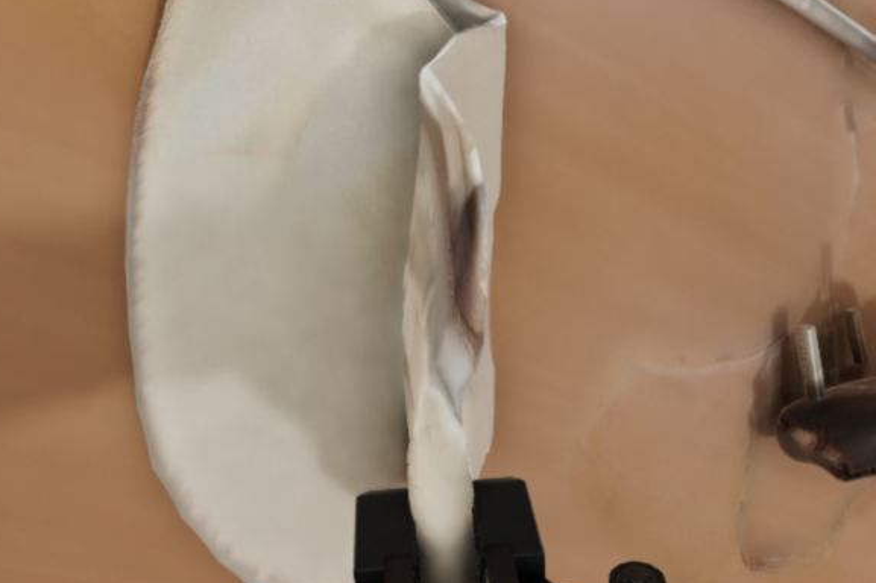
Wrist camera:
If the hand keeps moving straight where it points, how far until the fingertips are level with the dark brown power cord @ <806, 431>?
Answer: Something like 9.3 cm.
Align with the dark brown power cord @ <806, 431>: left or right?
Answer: Right, I think.
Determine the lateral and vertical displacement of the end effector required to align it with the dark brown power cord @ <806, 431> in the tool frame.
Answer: The gripper should go 10.3 cm to the right and 5.7 cm down.
